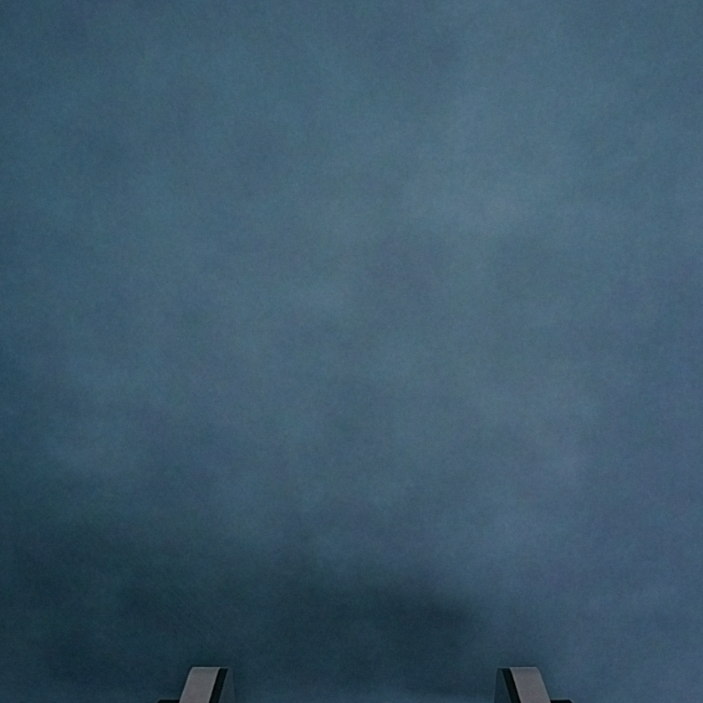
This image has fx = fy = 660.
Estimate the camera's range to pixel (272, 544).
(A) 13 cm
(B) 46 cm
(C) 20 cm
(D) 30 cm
(A) 13 cm
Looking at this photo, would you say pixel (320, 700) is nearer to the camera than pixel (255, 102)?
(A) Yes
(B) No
(B) No
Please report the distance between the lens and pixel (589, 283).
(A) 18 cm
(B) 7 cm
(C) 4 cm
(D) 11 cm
(D) 11 cm
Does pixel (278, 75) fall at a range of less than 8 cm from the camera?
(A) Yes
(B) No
(B) No
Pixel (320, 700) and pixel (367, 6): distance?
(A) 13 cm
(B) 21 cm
(A) 13 cm
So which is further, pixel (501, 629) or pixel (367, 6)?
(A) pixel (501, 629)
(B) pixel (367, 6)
(A) pixel (501, 629)
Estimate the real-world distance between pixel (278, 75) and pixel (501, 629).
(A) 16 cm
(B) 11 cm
(B) 11 cm
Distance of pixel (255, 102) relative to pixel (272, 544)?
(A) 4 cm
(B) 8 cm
(B) 8 cm
